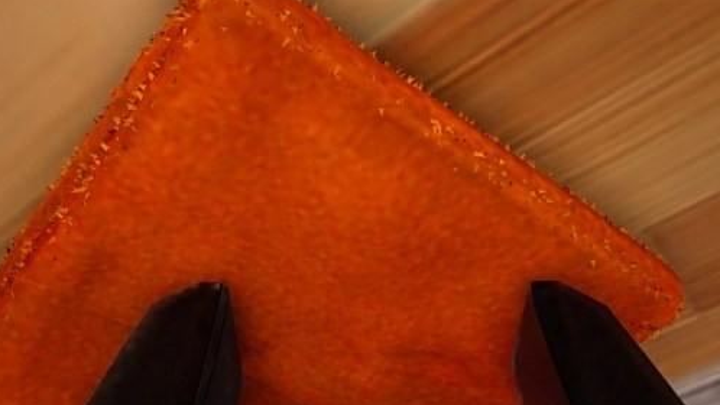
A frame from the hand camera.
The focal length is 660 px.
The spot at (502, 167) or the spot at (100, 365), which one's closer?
the spot at (502, 167)
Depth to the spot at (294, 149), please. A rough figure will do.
10 centimetres
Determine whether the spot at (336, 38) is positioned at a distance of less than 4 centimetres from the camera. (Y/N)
N
